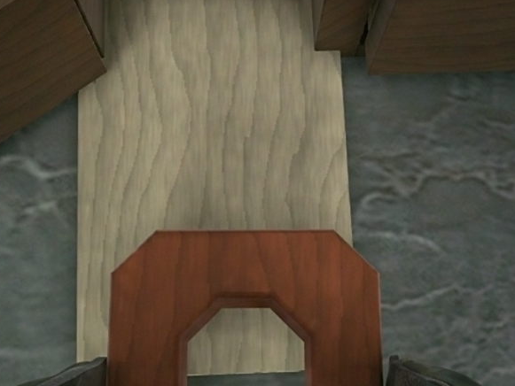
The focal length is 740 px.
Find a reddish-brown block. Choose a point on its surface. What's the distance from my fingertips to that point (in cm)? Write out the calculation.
Where the fingertips would meet: at (245, 344), depth ≈ 11.6 cm
Reddish-brown block: at (322, 289), depth ≈ 11.4 cm
Ahead = object depth - fingertip depth = 11.4 - 11.6 = -0.2 cm
Right of the fingertips ≈ 1.2 cm
Down from the fingertips ≈ -0.9 cm
Total distance = √(ahead² + right² + down²) = √((-0.2)² + 1.2² + (-0.9)²) = 1.5 cm
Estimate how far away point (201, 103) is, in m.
0.167
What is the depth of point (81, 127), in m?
0.166
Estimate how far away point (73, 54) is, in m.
0.151
